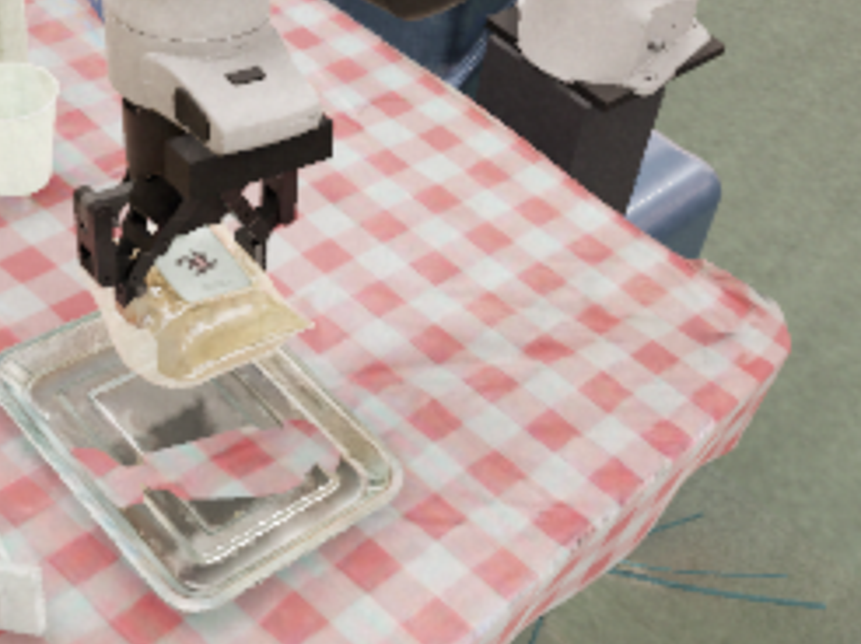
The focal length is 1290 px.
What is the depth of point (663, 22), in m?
1.312
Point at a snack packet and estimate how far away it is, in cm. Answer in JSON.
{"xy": [180, 323], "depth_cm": 78.2}
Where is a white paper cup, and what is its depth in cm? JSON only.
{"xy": [1, 166], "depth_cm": 98.2}
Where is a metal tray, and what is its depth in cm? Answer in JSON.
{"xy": [208, 568], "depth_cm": 81.4}
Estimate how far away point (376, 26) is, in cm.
151.2
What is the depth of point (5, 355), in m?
0.876
